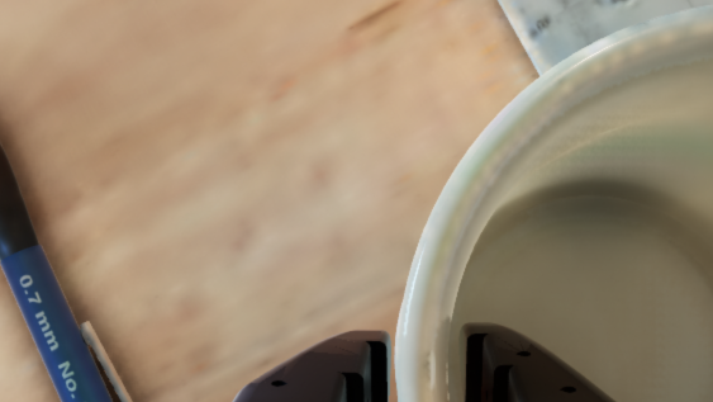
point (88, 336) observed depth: 0.258 metres
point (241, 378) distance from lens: 0.264 metres
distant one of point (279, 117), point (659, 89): Point (279, 117)
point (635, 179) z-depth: 0.204 metres
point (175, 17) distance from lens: 0.274 metres
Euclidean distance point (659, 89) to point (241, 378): 0.152 metres
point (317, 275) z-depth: 0.267 metres
